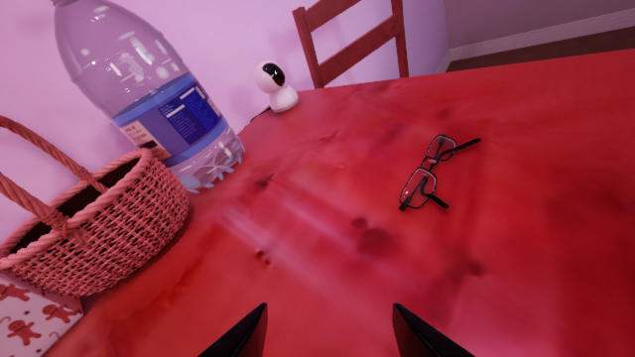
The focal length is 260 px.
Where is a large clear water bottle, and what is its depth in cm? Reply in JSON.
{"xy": [88, 39], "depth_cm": 35.5}
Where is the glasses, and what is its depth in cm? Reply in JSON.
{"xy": [421, 178], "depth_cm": 27.6}
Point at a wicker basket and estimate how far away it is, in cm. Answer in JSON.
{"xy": [126, 224], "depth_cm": 35.9}
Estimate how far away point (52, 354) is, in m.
0.34
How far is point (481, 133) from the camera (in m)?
0.31
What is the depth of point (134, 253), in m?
0.37
